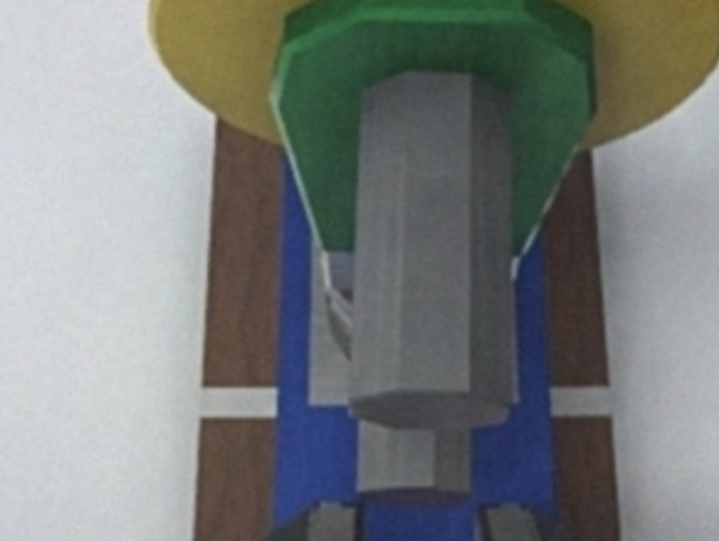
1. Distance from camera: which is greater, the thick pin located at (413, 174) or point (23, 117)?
I'd go with point (23, 117).
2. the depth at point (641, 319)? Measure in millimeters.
About 295 mm from the camera.
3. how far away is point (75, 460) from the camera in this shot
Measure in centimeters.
Maybe 28.6 cm.
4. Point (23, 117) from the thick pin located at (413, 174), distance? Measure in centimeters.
Just about 21.6 cm.
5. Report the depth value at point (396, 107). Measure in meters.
Maybe 0.119 m.
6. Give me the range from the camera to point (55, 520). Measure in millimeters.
Maybe 282 mm.
